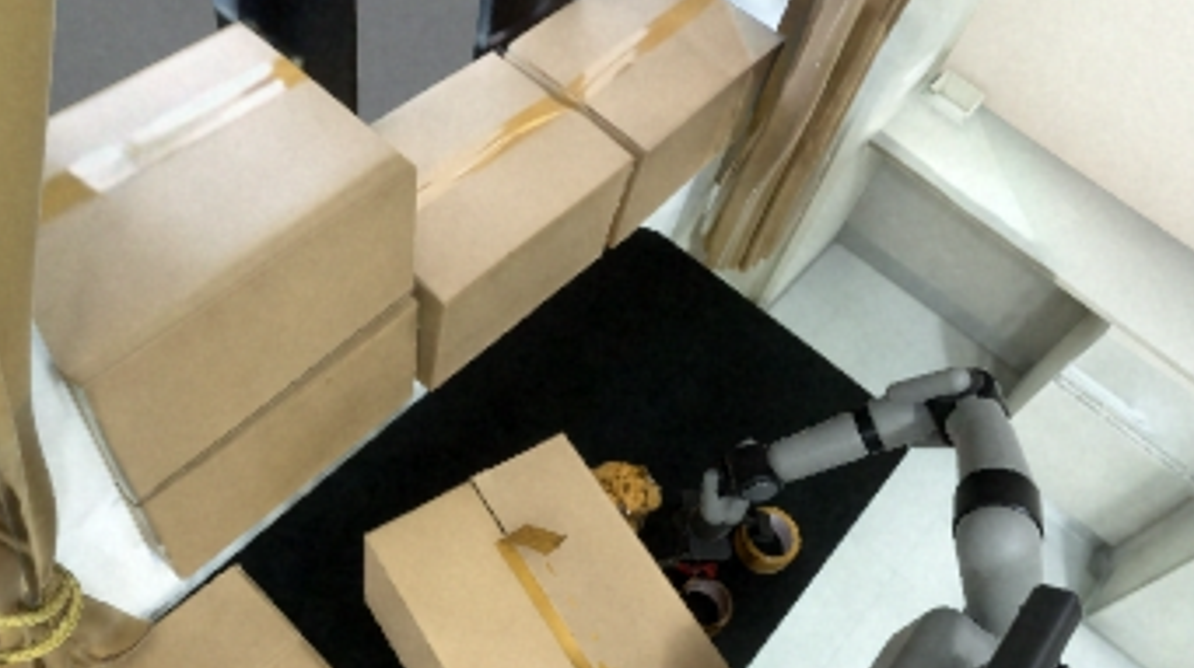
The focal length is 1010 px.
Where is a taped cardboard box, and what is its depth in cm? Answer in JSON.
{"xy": [688, 103], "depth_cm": 163.5}
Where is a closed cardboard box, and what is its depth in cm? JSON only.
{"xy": [225, 267], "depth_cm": 100.2}
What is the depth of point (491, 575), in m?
1.253
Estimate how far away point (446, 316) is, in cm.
135.6
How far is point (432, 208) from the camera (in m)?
1.408
